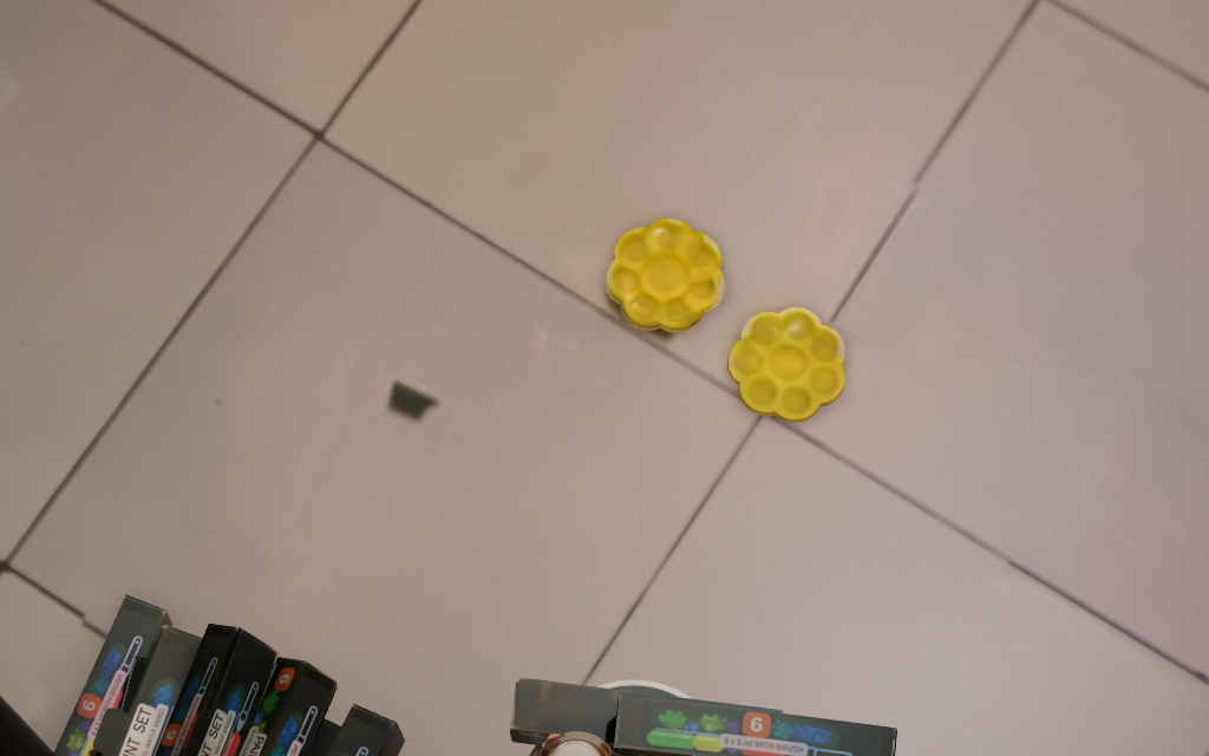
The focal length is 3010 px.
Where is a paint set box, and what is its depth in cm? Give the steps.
Location: (236, 693)
Edges: (183, 685), (254, 714)
Apparent span = √((254 − 183)² + (714 − 685)²) = 77 px
Real span ≈ 5.4 cm
Depth = focal length × real span ÷ apparent span = 3010 × 5.4 ÷ 77 = 211.1 cm
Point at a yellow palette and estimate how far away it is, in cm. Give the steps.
Location: (808, 378)
Edges: (727, 365), (844, 365)
Apparent span = 844 − 727 = 117 px
Real span ≈ 8.9 cm
Depth = focal length × real span ÷ apparent span = 3010 × 8.9 ÷ 117 = 229.0 cm
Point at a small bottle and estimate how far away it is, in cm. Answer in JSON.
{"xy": [553, 744], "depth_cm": 185.6}
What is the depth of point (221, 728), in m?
2.097
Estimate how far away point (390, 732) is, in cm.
210.9
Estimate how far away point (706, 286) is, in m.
2.331
